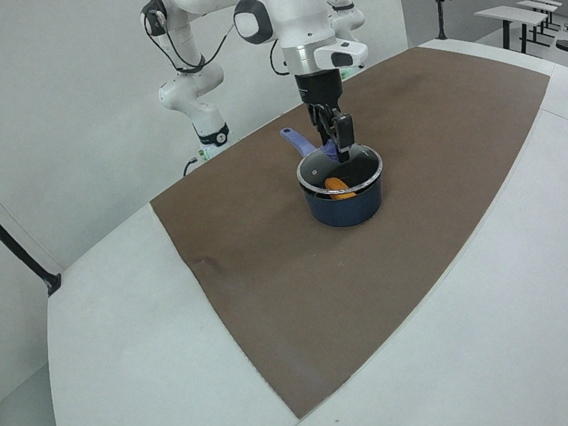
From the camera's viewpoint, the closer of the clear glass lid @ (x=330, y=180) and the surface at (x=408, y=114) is the clear glass lid @ (x=330, y=180).
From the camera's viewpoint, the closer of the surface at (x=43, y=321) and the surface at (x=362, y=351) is the surface at (x=362, y=351).
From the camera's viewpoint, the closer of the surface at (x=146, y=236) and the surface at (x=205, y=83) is the surface at (x=146, y=236).
